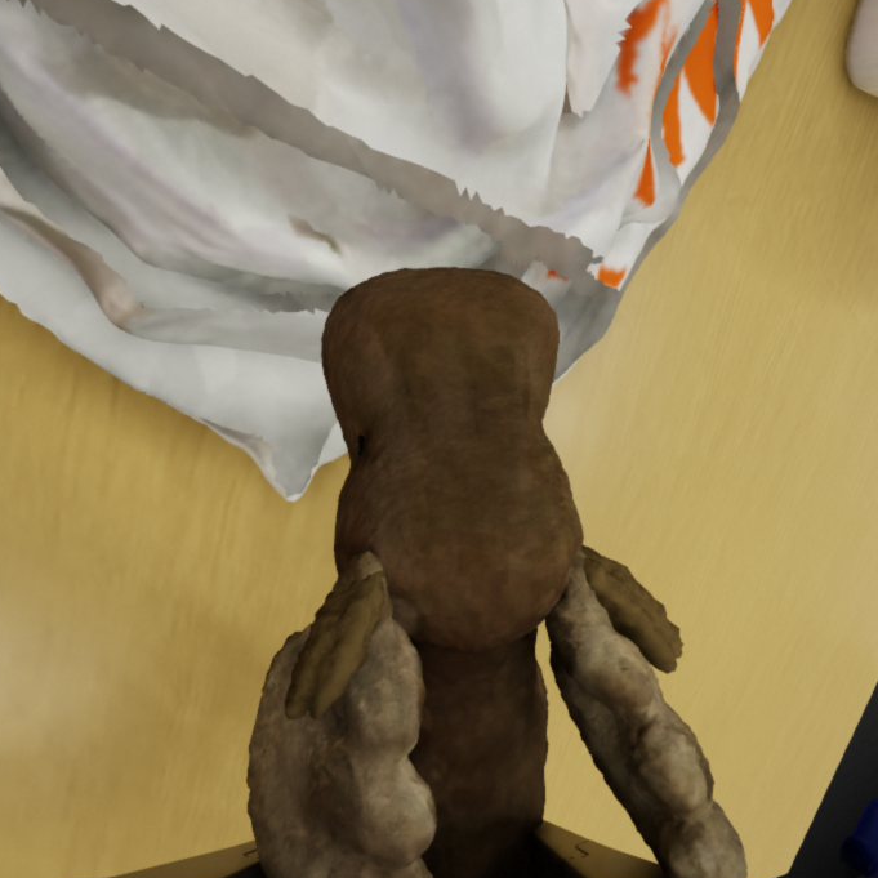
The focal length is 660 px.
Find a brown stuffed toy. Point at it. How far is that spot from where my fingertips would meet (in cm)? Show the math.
Where the fingertips would meet: pixel (441, 831), depth ≈ 17.0 cm
Brown stuffed toy: pixel (397, 776), depth ≈ 10.5 cm
Forward = object depth - fingertip depth = 10.5 - 17.0 = -6.5 cm
Right of the fingertips ≈ -0.3 cm
Down from the fingertips ≈ -4.6 cm
Straight-line distance = √(forward² + right² + down²) = √((-6.5)² + (-0.3)² + (-4.6)²) = 8.0 cm
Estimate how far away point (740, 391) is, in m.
0.37
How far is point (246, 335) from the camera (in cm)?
20.3
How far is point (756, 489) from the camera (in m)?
0.41
